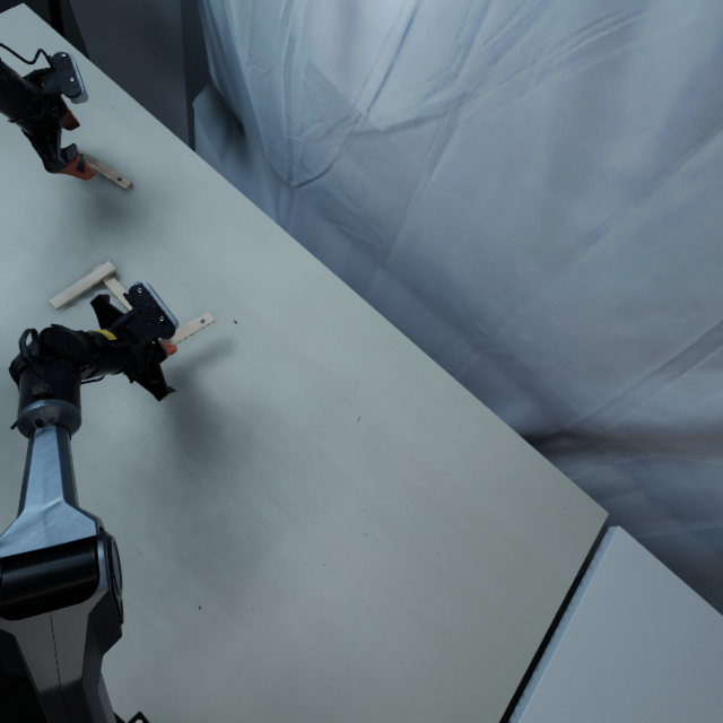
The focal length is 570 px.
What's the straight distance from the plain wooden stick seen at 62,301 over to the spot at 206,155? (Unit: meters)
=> Approximately 0.745 m.
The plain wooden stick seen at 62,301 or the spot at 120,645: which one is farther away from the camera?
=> The plain wooden stick seen at 62,301.
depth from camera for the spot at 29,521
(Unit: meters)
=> Approximately 0.486 m.
